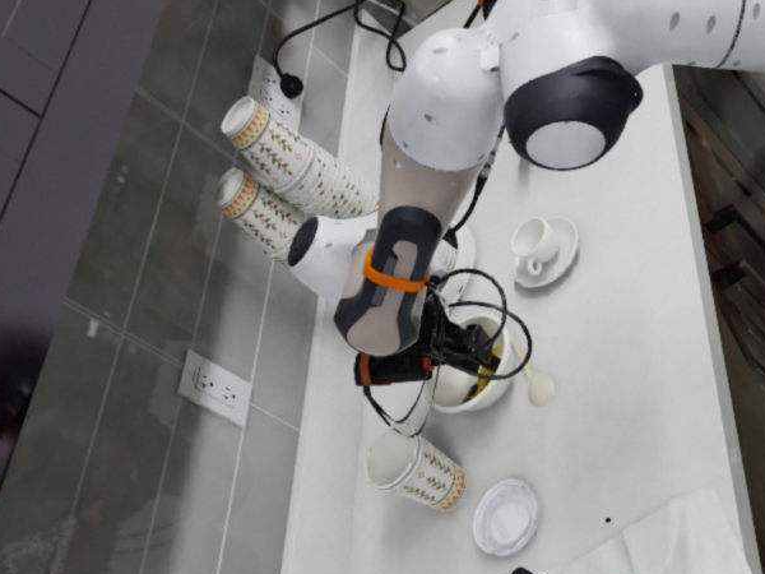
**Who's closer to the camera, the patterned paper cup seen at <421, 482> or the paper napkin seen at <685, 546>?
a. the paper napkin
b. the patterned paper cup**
a

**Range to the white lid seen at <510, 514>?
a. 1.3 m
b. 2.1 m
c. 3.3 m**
a

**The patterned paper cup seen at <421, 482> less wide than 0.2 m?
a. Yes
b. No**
a

